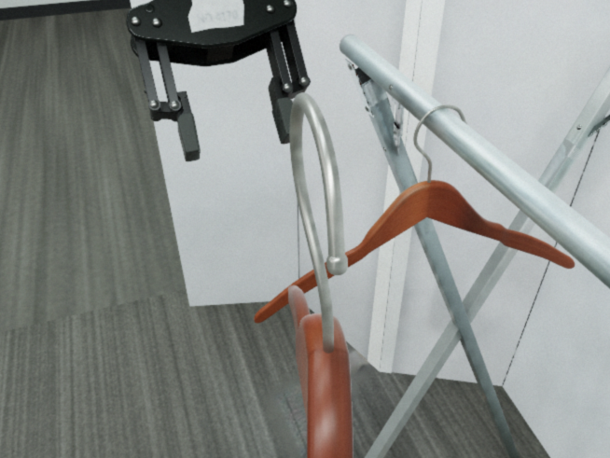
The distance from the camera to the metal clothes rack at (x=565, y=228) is 0.40 m.
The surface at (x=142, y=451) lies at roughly 1.59 m from the camera.
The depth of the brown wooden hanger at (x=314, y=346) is 0.18 m.
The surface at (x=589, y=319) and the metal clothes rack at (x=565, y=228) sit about 1.07 m from each other.
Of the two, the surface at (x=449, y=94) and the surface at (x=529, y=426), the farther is the surface at (x=529, y=426).
